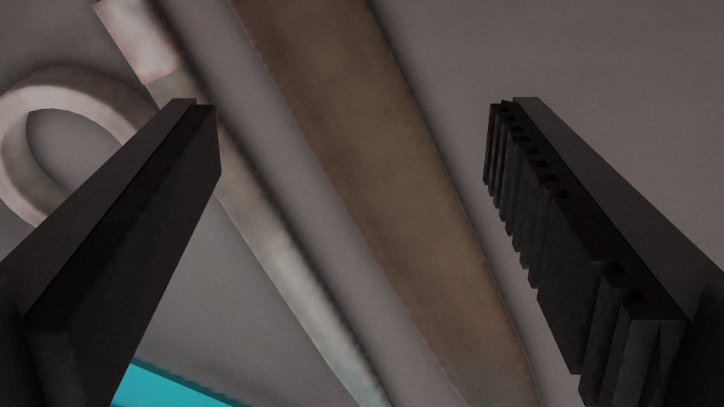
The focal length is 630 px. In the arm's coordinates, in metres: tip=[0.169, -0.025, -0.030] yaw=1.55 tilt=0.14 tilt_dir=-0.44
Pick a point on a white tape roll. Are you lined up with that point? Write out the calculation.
White tape roll: pixel (7, 150)
Going straight down, the gripper lands at: (367, 33)
Offset right in the image ≈ -0.090 m
Offset up in the image ≈ -0.031 m
Image right, in the arm's axes = (cos(yaw), sin(yaw)) = (cos(1.55), sin(1.55)) = (0.021, 1.000)
Image up, in the arm's axes = (-sin(yaw), cos(yaw)) = (-1.000, 0.021)
Move = offset right × image right + offset up × image up = -0.090 × (0.021, 1.000) + (-0.031) × (-1.000, 0.021) = (0.029, -0.091) m
Goal = tip + move = (0.169, -0.025) + (0.029, -0.091) = (0.198, -0.116) m
Distance to move = √(0.029² + (-0.091)²) = 0.096 m
Lined up (within 0.02 m)? 0.096 ≥ 0.02, so no
